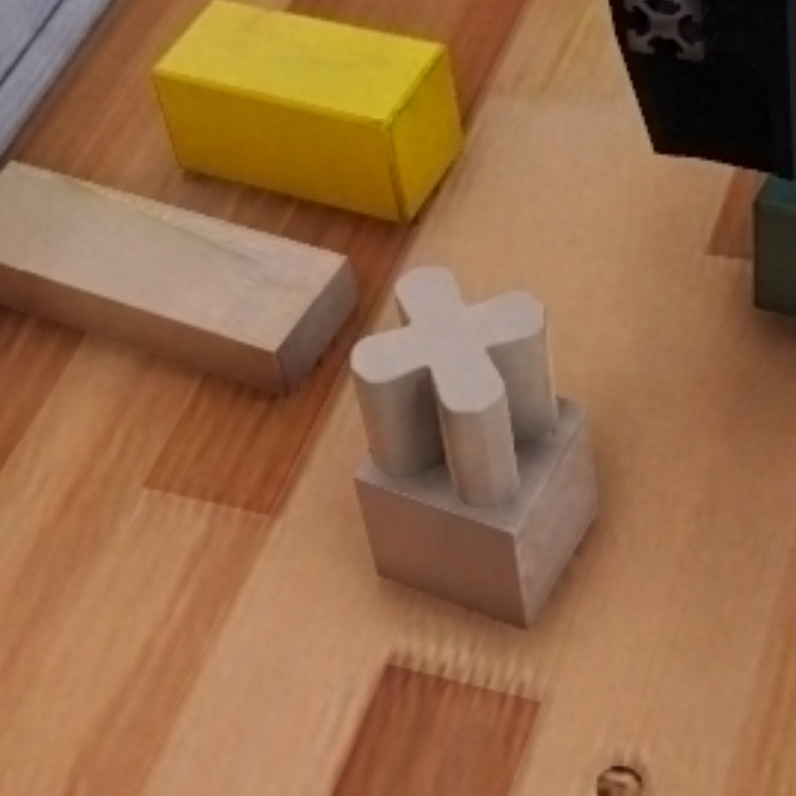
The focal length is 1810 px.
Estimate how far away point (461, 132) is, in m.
0.401
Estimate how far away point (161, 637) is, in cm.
33.1
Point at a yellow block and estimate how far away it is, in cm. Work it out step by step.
Position in the image: (268, 93)
Opposite edges: (155, 67), (463, 144)
Span in the image = sqrt((463 - 155)^2 + (144 - 67)^2) = 317 px
Actual span: about 7.0 cm
Depth = focal length * actual span / span in the image = 1810 * 7.0 / 317 = 40.0 cm
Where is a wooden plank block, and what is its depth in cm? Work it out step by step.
Position in the image: (81, 280)
Opposite edges: (125, 343), (169, 205)
Span in the image = sqrt((169 - 125)^2 + (343 - 205)^2) = 145 px
Actual span: about 3.2 cm
Depth = focal length * actual span / span in the image = 1810 * 3.2 / 145 = 39.9 cm
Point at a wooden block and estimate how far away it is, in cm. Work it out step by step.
Position in the image: (524, 556)
Opposite edges: (374, 560), (596, 496)
Span in the image = sqrt((596 - 374)^2 + (560 - 496)^2) = 231 px
Actual span: about 4.1 cm
Depth = focal length * actual span / span in the image = 1810 * 4.1 / 231 = 32.1 cm
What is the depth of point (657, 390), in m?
0.345
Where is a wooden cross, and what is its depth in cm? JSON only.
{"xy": [491, 348], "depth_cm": 28.8}
